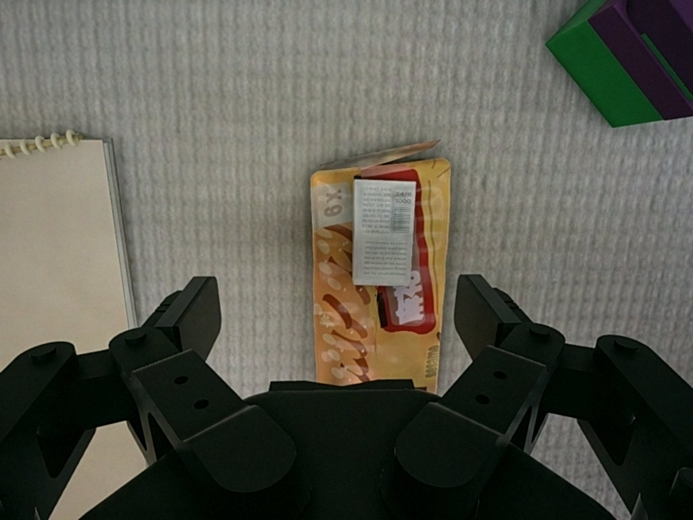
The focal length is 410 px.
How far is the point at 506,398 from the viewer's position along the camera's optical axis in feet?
0.243

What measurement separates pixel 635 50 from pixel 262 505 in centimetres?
22.5

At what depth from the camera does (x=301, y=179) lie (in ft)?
0.777

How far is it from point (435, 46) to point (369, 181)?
89 millimetres

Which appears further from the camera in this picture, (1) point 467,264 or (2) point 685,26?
(1) point 467,264

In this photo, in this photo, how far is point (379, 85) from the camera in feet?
0.748

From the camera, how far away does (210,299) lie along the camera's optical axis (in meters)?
0.136

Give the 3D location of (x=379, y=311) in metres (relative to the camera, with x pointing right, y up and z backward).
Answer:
(0.019, -0.029, -0.232)

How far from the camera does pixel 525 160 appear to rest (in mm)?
241

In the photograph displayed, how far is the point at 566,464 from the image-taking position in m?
0.287

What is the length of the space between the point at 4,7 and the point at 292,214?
0.179m

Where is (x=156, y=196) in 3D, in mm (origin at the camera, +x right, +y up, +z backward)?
(-108, 36, -234)

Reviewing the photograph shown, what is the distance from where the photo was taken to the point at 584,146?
0.788ft

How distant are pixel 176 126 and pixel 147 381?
18.6 centimetres

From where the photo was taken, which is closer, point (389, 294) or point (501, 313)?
point (501, 313)

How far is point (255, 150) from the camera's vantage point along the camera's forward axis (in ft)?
0.762

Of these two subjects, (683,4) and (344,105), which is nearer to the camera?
(683,4)
